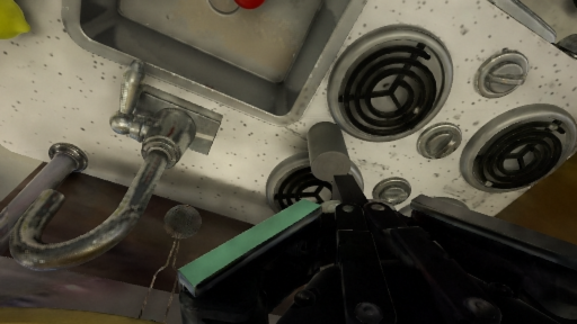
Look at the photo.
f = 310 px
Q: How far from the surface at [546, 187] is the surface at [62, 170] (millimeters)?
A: approximately 619 mm
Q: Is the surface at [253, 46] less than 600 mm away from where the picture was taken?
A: yes
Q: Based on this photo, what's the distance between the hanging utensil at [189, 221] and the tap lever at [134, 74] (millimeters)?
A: approximately 164 mm
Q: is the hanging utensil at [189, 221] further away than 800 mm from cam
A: no
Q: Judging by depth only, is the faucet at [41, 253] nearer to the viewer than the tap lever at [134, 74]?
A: yes
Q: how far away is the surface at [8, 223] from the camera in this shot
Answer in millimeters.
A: approximately 291 mm
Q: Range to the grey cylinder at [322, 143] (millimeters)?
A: approximately 333 mm
